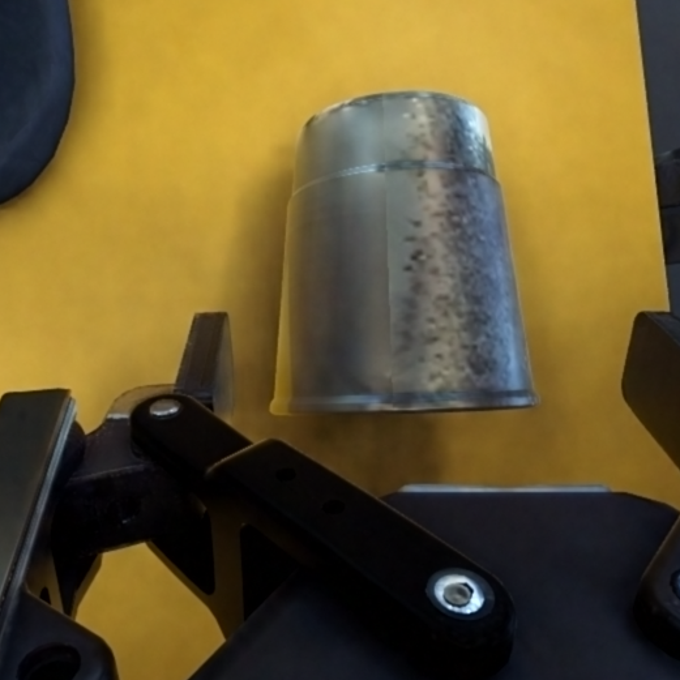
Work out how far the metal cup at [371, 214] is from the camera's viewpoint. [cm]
Looks like 15.2 cm.
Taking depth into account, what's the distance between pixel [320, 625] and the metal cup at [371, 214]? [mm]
Roughly 96 mm in a straight line.
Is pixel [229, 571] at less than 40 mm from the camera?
No
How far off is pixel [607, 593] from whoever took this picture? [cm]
Around 8.2 cm.
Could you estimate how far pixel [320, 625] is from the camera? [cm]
7.6 cm, roughly.
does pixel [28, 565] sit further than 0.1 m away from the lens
No
